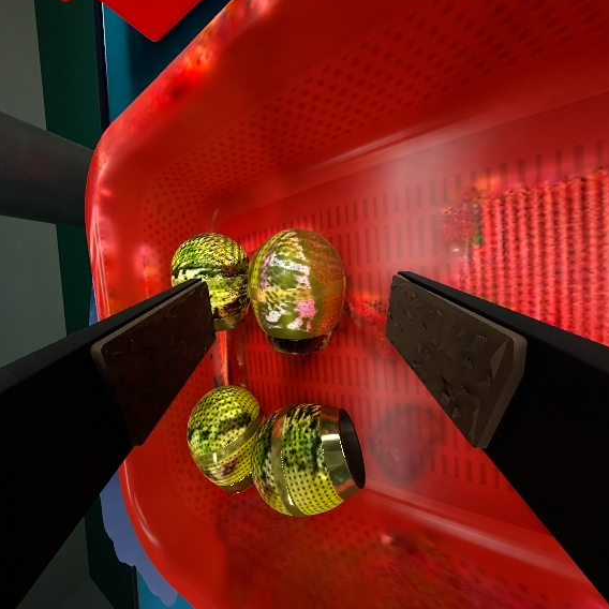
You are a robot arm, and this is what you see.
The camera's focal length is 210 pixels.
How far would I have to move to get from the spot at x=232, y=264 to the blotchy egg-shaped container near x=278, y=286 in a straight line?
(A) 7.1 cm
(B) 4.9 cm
B
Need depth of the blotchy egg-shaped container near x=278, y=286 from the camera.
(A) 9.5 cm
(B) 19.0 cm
A
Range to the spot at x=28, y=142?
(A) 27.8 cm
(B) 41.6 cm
A
